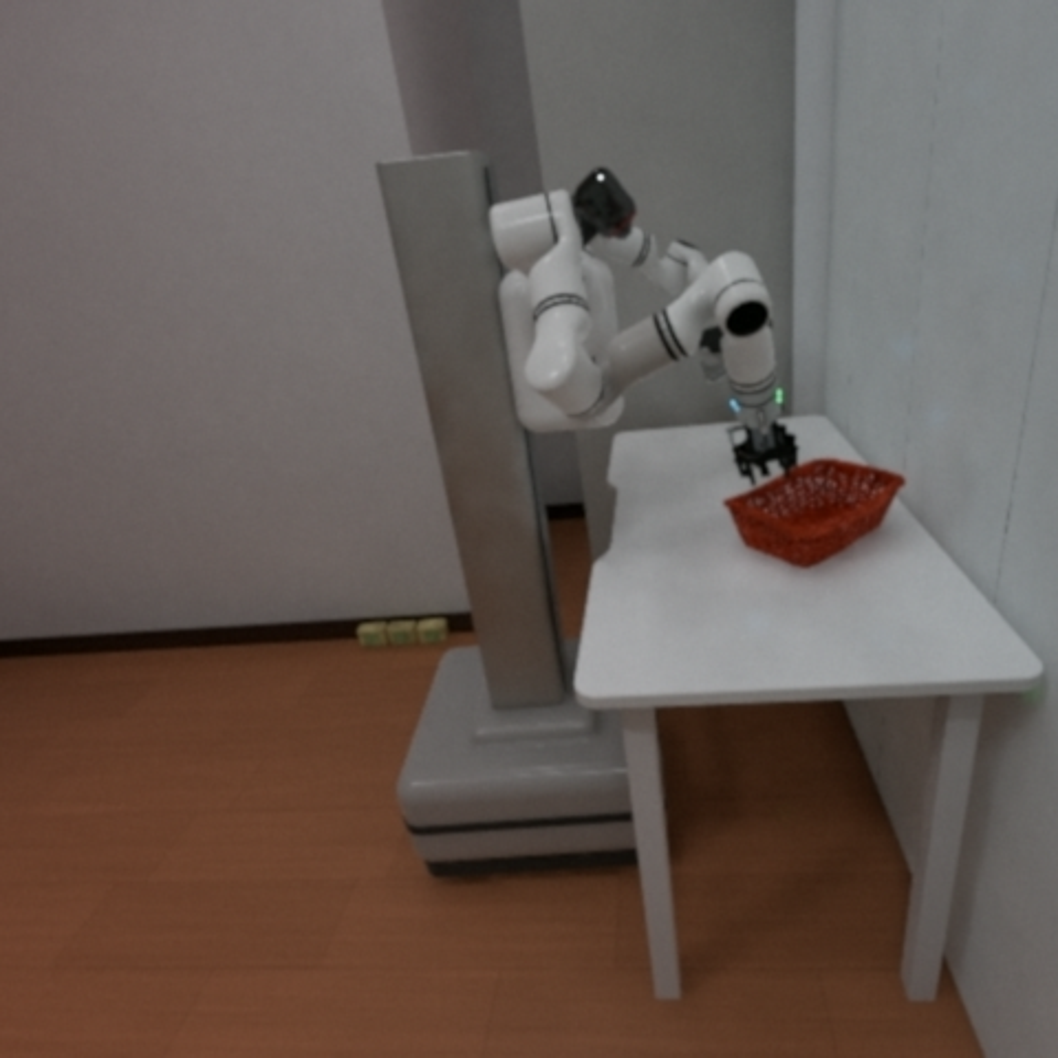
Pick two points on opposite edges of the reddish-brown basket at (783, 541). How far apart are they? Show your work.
Real span ~ 29.3 cm
Edges: (744, 544), (897, 474)
Apparent span = sqrt((897 - 744)**2 + (544 - 474)**2) = 168 px
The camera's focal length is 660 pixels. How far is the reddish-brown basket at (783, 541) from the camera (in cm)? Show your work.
Depth = focal length * real span / apparent span = 660 * 29.3 / 168 = 115.1 cm
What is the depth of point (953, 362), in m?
1.007
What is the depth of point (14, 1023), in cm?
130.0
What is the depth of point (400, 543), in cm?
228.1
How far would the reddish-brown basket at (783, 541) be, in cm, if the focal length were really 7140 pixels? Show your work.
Depth = focal length * real span / apparent span = 7140 * 29.3 / 168 = 1245.2 cm
